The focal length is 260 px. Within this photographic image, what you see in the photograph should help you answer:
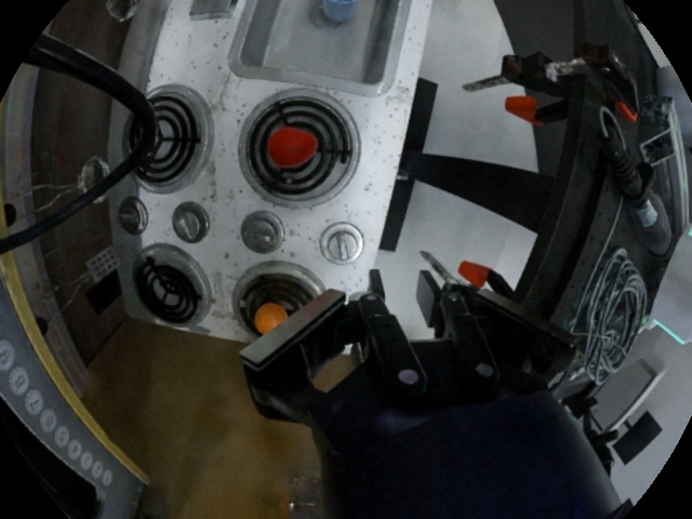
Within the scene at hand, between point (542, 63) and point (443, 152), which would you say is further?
point (443, 152)

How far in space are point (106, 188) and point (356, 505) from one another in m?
0.12

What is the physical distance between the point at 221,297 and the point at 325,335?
10.68 inches

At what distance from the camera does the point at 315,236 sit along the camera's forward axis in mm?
307

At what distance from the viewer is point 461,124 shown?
77.4 centimetres

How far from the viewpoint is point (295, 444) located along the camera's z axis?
23.2 cm

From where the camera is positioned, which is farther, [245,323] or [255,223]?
[245,323]

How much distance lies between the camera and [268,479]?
186mm

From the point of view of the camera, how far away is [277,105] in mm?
225

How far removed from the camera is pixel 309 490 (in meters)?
0.16

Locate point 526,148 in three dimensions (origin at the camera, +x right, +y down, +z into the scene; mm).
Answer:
(729, -449, 818)

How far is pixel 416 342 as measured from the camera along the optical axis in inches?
3.81

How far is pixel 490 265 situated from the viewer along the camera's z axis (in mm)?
1023

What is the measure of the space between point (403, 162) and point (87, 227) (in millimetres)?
793

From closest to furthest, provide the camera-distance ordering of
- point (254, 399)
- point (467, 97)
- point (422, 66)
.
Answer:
point (254, 399), point (422, 66), point (467, 97)

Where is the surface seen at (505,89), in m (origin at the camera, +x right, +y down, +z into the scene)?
(0.606, -0.648, 0.716)

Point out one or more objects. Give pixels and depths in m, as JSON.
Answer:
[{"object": "slotted grey plate", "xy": [101, 277], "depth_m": 0.202}, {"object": "grey cable", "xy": [616, 358], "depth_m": 0.171}, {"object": "red fruit", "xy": [303, 146], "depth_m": 0.215}, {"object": "hob knob", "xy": [337, 244], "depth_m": 0.300}, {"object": "hanging round utensil", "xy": [93, 164], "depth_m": 0.167}]

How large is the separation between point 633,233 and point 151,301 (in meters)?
0.65
